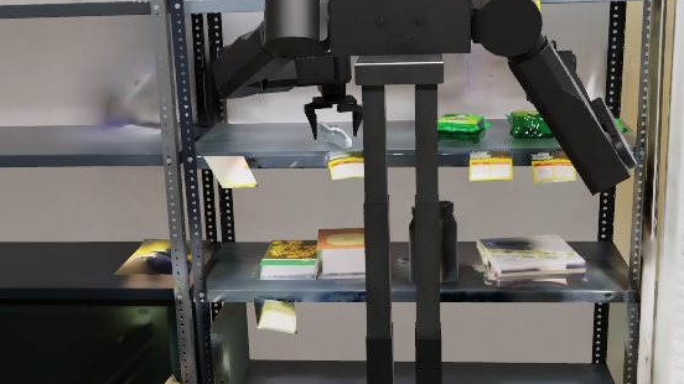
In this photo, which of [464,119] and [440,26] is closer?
[440,26]

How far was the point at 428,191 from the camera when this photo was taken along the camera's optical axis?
1654 millimetres

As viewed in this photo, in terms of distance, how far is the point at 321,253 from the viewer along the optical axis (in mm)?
2372

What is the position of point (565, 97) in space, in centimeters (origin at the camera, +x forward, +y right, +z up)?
(172.0, 42.3, 17.9)

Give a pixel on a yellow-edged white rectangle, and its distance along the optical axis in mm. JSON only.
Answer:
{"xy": [343, 161], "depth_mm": 2222}

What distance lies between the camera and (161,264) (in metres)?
2.44

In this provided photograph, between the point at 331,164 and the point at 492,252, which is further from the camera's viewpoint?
the point at 492,252

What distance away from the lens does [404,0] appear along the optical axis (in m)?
1.65

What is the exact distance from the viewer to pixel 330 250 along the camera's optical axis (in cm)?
237.0

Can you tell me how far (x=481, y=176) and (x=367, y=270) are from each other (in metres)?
0.60

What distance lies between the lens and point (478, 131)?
2222 millimetres

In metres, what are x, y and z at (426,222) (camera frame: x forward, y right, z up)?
(1.667, 0.156, -0.056)

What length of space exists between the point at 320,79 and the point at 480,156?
0.43 metres

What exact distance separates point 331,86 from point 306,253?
0.50 metres

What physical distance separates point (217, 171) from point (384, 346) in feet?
2.40

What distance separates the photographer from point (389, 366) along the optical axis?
1.75 metres

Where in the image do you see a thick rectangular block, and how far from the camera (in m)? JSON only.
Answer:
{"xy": [301, 253], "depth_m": 2.476}

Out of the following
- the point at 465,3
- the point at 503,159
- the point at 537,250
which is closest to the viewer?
the point at 465,3

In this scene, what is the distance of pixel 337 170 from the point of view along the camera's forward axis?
2.23 metres
